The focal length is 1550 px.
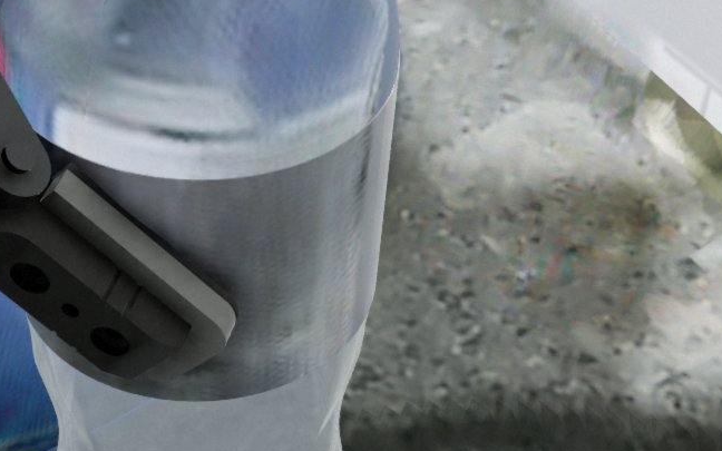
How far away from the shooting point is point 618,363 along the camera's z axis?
1.624 ft

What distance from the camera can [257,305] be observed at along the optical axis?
0.254m

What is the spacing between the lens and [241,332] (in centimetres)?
25.7

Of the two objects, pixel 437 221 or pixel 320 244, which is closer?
pixel 320 244

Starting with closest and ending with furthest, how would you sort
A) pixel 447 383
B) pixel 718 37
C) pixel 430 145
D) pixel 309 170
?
pixel 309 170, pixel 447 383, pixel 718 37, pixel 430 145

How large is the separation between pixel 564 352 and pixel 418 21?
18.0 cm

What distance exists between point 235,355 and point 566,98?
0.343 metres

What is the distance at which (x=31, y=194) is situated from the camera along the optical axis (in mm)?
225

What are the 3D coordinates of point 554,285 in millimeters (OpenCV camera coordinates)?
(65, 20, 518)

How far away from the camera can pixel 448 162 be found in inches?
21.91

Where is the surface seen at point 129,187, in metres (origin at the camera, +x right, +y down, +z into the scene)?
(-0.035, -0.006, 0.234)

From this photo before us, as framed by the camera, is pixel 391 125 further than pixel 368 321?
No

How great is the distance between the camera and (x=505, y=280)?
0.517m

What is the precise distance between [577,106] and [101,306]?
37.0cm

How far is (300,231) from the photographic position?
24.7cm

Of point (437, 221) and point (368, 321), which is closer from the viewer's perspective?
point (368, 321)

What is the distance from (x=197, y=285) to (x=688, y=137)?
344mm

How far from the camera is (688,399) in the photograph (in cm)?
48.5

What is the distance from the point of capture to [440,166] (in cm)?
55.4

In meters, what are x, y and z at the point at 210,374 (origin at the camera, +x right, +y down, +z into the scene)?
(-0.026, 0.025, 0.263)

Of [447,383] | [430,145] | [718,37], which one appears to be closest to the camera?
[447,383]

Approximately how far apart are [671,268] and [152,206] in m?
0.322

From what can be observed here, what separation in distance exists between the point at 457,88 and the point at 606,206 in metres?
0.079
